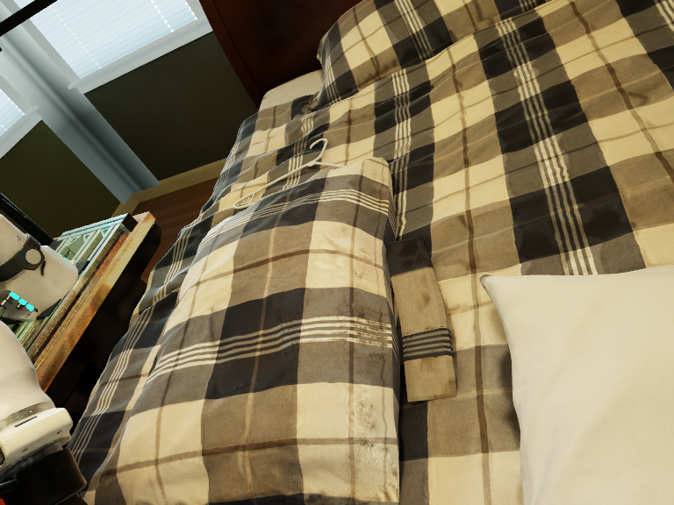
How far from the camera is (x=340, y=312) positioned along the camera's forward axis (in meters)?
0.741

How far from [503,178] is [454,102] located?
365mm

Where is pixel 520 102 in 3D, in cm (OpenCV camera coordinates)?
(39.4, -32.3, 107.9)

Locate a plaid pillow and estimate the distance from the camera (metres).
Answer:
(239, 390), 0.722 metres

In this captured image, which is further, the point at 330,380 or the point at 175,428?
the point at 175,428

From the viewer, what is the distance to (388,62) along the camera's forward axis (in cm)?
151.1

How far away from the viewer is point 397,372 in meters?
0.734

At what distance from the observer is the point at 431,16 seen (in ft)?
4.828

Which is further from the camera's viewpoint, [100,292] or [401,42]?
[401,42]

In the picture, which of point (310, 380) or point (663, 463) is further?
point (310, 380)

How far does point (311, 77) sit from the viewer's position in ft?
6.136

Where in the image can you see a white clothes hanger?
(337, 166)

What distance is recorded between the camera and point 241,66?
6.894 ft

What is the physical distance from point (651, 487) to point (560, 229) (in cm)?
43.8

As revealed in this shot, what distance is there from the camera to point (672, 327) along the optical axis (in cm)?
52.6

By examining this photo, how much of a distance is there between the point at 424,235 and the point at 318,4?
1328 millimetres

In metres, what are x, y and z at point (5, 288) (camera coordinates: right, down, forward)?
(-0.746, 0.082, 1.132)

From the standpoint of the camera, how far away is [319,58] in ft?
6.215

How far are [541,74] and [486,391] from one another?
782mm
